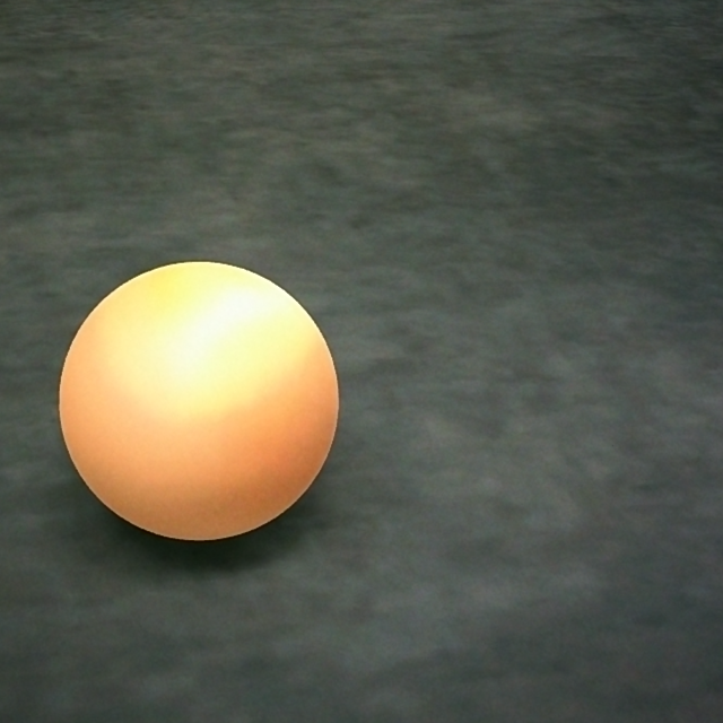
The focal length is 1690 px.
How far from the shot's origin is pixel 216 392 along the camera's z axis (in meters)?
0.348

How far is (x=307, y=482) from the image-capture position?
371mm

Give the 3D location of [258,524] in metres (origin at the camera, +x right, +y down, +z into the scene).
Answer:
(-0.023, 0.036, 0.371)

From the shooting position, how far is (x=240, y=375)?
350mm

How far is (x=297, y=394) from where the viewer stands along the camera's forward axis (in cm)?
35.7

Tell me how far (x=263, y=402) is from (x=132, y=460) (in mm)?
30

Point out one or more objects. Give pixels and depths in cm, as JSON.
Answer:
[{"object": "ball", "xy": [192, 372], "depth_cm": 34.8}]

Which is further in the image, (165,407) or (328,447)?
(328,447)

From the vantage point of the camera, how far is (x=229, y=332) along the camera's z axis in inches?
13.87

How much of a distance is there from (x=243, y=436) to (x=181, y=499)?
0.020 m

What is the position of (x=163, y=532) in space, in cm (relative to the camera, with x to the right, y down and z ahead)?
(-4.3, 3.7, 36.8)

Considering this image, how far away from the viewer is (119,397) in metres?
0.351

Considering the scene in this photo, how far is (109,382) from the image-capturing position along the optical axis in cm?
35.2

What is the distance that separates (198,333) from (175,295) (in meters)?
0.012

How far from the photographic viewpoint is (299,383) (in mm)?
358

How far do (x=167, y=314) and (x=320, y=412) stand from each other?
0.039 m

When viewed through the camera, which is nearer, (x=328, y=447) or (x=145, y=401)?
(x=145, y=401)
